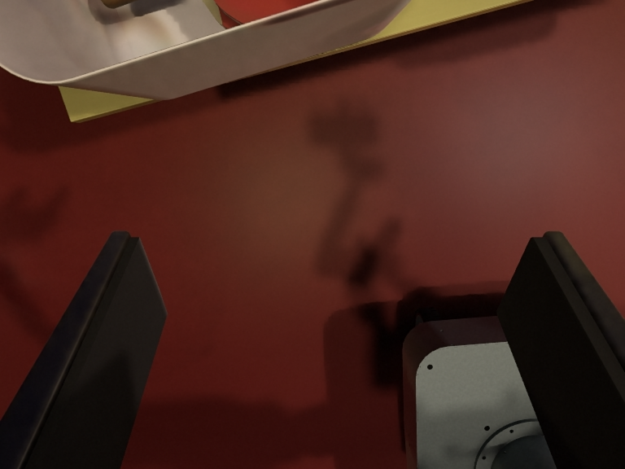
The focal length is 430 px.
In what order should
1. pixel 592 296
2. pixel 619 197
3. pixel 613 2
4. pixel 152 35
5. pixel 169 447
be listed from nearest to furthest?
pixel 592 296 → pixel 152 35 → pixel 613 2 → pixel 619 197 → pixel 169 447

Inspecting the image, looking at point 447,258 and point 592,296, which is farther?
point 447,258

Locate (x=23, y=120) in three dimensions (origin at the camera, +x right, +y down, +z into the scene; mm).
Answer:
(-782, -309, 1169)

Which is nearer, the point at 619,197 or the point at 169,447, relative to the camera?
the point at 619,197

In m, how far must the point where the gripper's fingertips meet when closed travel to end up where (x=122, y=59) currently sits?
0.44

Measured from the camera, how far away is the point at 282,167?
119.7 cm

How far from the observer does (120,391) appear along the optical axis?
8.8 centimetres

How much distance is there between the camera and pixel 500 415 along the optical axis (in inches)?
37.76

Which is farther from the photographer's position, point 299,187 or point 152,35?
point 299,187

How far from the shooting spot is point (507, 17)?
1127 mm

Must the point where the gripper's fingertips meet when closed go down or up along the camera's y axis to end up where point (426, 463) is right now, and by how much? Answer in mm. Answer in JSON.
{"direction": "down", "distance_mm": 509}

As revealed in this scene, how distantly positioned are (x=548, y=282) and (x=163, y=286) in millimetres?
1272

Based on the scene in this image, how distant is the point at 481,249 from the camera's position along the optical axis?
124.4 cm

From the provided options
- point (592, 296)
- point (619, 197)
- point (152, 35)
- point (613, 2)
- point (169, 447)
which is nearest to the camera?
point (592, 296)

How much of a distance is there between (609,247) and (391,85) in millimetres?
779

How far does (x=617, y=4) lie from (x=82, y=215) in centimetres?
154.0

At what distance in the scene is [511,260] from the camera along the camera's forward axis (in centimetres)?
125.0

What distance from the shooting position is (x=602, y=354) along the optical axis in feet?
0.25

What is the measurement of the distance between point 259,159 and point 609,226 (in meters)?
1.01

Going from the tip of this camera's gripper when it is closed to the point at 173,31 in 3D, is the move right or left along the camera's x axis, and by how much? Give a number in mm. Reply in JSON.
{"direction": "left", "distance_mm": 148}

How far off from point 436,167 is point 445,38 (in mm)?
334

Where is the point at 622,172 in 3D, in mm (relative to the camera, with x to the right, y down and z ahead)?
(862, -173, 1204)

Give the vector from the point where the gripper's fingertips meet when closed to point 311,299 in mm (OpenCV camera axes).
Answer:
(-9, 179, 1162)

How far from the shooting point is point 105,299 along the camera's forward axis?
84mm

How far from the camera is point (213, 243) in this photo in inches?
48.68

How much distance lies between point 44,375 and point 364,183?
1163 millimetres

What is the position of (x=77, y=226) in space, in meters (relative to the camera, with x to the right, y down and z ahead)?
(-0.665, -0.022, 1.225)
